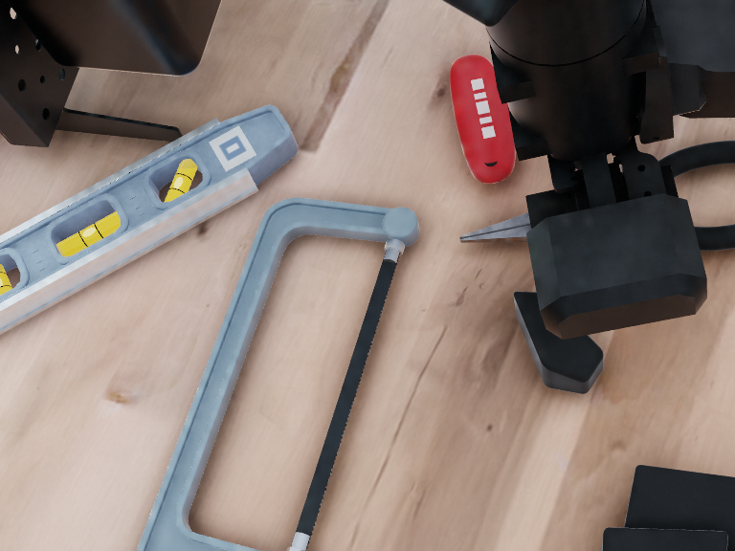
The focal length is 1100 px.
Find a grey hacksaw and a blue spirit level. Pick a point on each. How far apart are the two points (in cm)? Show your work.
Grey hacksaw: at (307, 216), depth ≈ 55.6 cm
Blue spirit level: at (246, 152), depth ≈ 57.1 cm
Offset across the image ≈ 4.7 cm
Depth offset = 57.1 - 55.6 = 1.5 cm
Straight-line distance = √(offset across the image² + depth offset²) = √(4.7² + 1.5²) = 4.9 cm
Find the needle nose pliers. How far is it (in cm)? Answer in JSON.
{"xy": [686, 163], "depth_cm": 53.7}
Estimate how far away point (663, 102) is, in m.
0.403
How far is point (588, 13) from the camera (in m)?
0.355
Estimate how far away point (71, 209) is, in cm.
56.9
